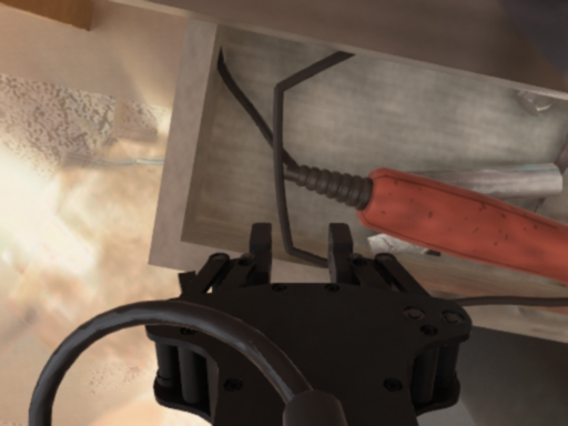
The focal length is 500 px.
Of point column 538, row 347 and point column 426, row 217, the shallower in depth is point column 426, row 217.
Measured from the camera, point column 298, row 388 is 5.6 centimetres away.
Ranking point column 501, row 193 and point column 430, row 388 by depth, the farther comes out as point column 501, row 193.
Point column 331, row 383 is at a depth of 11.6 centimetres.
